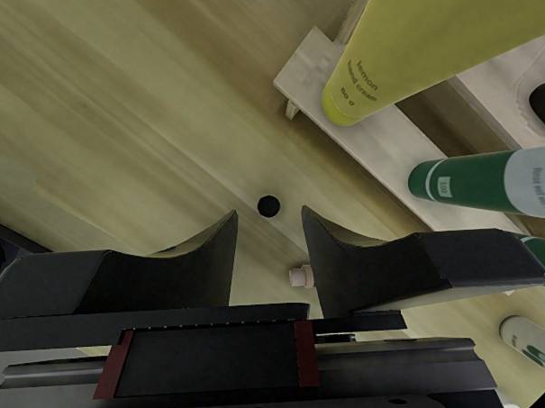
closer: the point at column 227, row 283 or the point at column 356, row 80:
The point at column 356, row 80
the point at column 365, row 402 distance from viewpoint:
1.0 inches
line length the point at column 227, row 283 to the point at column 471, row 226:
8.4 inches
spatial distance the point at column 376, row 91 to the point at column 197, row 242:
4.5 inches
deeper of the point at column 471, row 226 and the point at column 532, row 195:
The point at column 471, row 226
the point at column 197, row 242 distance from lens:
3.4 inches
